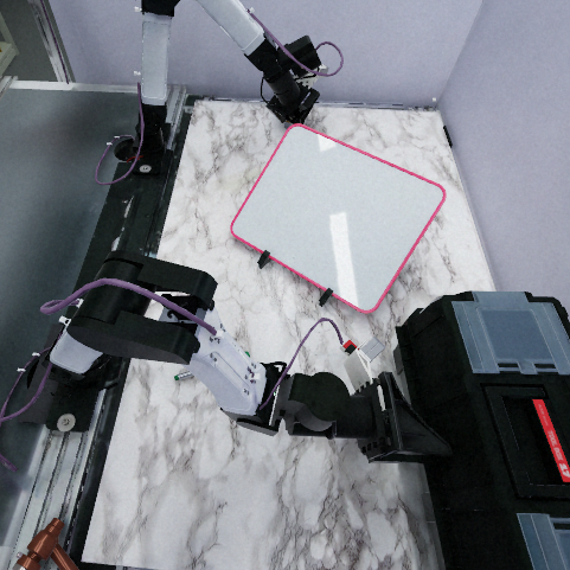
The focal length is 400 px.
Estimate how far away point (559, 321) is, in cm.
54.6
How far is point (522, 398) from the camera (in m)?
0.511
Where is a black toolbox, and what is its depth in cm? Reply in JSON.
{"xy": [508, 542], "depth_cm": 41.4}
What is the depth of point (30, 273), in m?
0.844
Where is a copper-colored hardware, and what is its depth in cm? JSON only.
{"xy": [39, 548], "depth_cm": 54.9}
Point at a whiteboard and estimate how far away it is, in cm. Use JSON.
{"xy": [312, 190], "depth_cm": 82.0}
